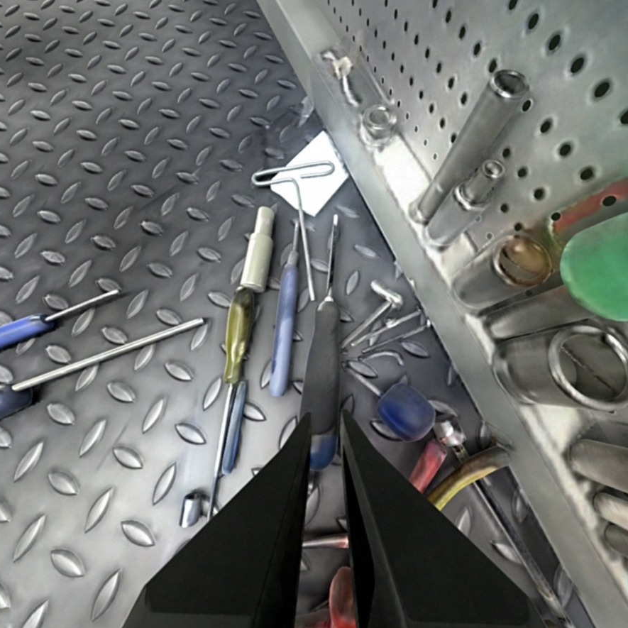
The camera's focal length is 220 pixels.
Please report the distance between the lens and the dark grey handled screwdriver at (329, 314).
Around 163 mm.
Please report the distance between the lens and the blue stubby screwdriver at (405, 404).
Around 133 mm.
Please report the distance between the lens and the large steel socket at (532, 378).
Around 107 mm.
